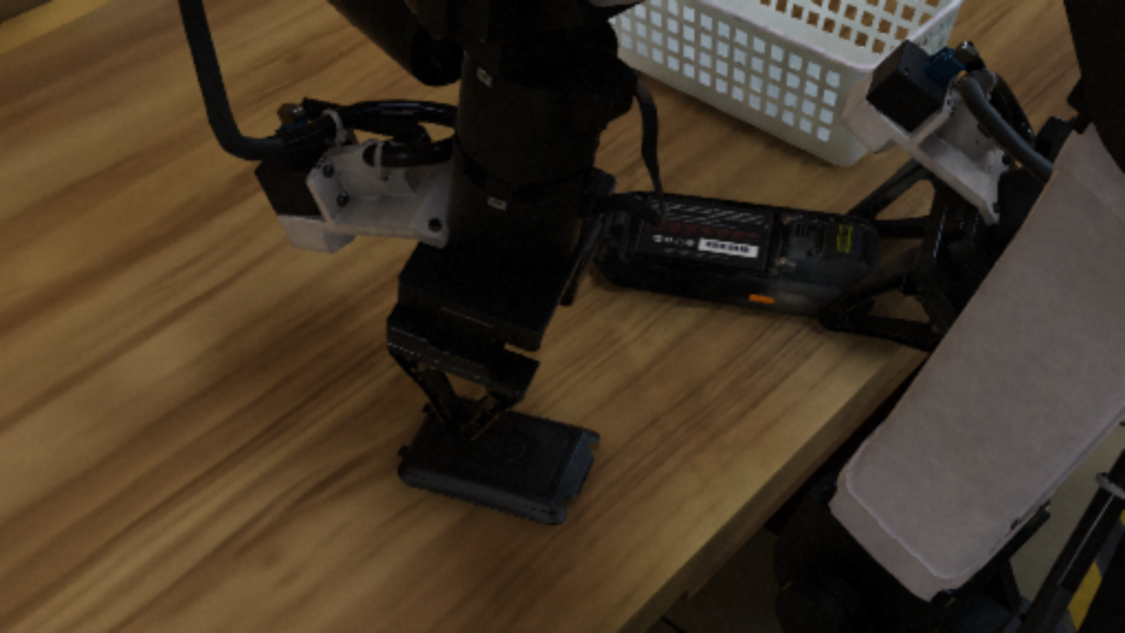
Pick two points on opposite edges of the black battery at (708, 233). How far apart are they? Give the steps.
Physical size ~ 7.2 cm
Opposite edges: (639, 224), (769, 242)
Apparent size = sqrt((769 - 639)**2 + (242 - 224)**2) = 131 px
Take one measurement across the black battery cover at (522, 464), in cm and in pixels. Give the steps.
Physical size ~ 8.7 cm
Opposite edges: (414, 435), (584, 481)
Apparent size = sqrt((584 - 414)**2 + (481 - 435)**2) = 176 px
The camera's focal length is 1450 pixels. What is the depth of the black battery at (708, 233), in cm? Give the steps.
Depth = focal length * physical size / apparent size = 1450 * 7.2 / 131 = 79.7 cm
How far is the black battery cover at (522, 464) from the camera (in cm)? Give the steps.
Depth = focal length * physical size / apparent size = 1450 * 8.7 / 176 = 71.7 cm
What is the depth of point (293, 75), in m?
0.949
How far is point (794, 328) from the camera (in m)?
0.784
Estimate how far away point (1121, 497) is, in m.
0.434
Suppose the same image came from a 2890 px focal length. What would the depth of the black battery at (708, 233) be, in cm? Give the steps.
Depth = focal length * physical size / apparent size = 2890 * 7.2 / 131 = 158.8 cm
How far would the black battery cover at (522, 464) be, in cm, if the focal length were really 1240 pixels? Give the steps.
Depth = focal length * physical size / apparent size = 1240 * 8.7 / 176 = 61.3 cm
